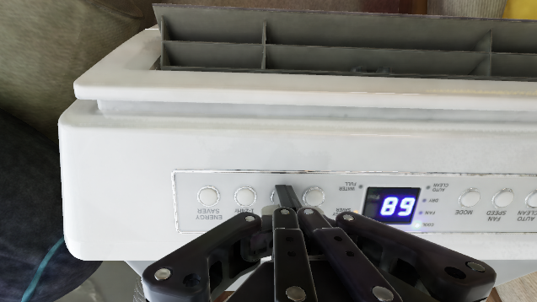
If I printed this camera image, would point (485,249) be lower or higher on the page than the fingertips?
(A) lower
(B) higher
(A) lower
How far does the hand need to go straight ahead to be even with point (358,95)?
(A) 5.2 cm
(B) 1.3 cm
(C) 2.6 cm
(B) 1.3 cm
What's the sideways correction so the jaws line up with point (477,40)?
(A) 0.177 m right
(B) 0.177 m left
(A) 0.177 m right
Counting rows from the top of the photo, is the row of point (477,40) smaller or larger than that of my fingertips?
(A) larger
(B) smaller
(B) smaller
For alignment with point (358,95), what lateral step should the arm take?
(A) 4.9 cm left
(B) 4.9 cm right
(B) 4.9 cm right
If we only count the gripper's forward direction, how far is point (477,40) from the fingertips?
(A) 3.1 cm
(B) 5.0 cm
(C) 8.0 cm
(C) 8.0 cm
